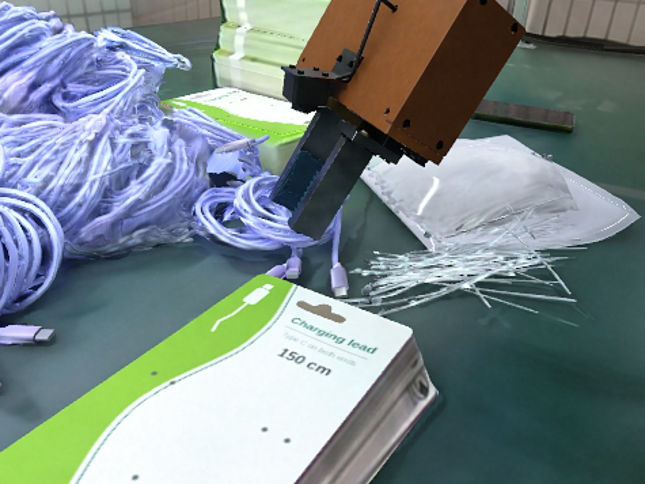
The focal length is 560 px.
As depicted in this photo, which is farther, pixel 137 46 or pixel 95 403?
pixel 137 46

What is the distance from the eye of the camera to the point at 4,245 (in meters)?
0.340

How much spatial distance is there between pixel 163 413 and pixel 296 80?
0.660 ft

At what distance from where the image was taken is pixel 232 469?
0.692 ft

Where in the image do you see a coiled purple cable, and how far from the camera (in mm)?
(334, 230), 417 mm

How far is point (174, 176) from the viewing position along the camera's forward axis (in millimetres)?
421

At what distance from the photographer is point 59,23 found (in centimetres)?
57.5

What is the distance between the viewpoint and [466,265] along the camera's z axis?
0.395 meters

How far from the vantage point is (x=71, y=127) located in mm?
426

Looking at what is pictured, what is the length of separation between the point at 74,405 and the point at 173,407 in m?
0.040

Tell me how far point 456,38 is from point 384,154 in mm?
81

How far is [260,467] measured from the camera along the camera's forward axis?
21.2 cm

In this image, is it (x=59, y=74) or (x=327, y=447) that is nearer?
(x=327, y=447)

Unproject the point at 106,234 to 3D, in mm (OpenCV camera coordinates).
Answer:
(-150, -5, 400)

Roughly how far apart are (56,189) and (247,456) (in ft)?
0.816

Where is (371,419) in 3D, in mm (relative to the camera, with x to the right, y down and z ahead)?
(22, 78, 247)

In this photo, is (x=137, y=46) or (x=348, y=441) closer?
(x=348, y=441)

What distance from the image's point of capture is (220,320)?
292 millimetres
